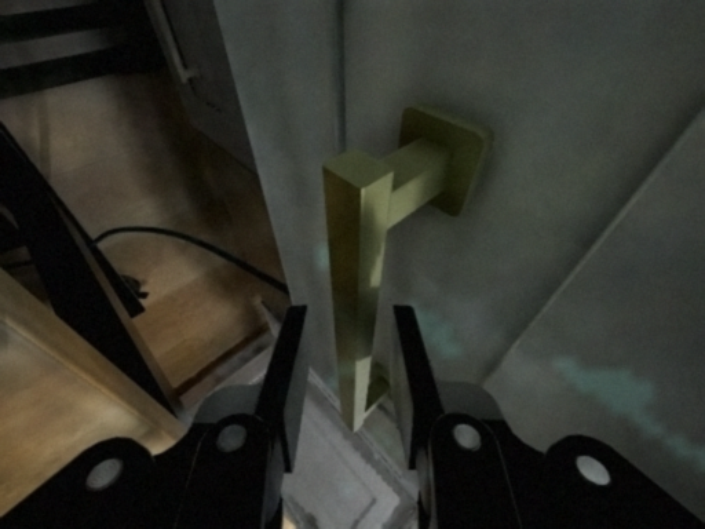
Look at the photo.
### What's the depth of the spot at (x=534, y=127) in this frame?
That's 53 mm.

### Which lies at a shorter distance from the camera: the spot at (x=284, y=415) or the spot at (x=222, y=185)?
Looks like the spot at (x=284, y=415).

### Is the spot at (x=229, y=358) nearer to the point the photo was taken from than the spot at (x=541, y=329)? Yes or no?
No

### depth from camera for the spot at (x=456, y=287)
Approximately 88 mm.

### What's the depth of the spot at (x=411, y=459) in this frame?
Estimated at 69 mm.

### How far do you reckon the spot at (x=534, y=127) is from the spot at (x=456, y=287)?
It's about 46 mm.

